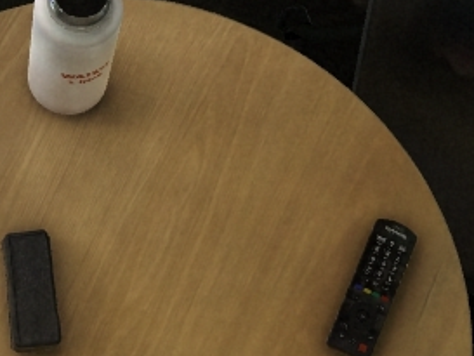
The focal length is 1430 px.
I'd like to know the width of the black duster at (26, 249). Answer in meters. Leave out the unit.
0.05
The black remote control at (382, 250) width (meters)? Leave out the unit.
0.05
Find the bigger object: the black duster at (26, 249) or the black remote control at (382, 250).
black remote control
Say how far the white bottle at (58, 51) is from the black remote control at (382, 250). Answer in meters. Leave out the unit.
0.43
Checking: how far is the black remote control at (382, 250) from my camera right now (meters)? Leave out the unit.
1.56
